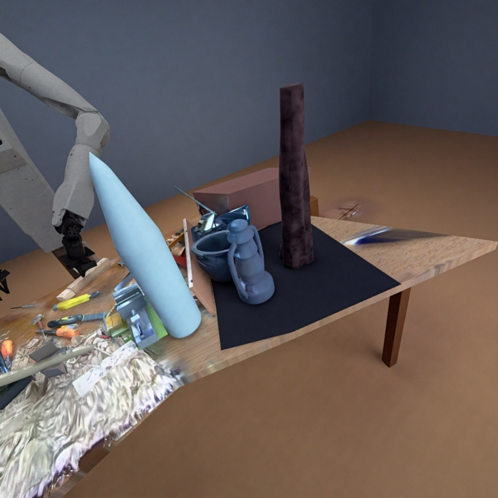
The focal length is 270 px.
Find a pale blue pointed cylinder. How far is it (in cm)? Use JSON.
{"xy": [140, 248], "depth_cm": 60.6}
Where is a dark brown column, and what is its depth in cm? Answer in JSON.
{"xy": [293, 248], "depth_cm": 87.0}
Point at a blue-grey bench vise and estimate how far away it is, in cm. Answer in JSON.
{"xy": [135, 326], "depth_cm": 74.5}
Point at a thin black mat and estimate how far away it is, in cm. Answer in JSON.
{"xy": [321, 280], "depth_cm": 86.2}
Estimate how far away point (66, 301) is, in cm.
105.8
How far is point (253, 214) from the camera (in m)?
1.139
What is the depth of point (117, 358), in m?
0.776
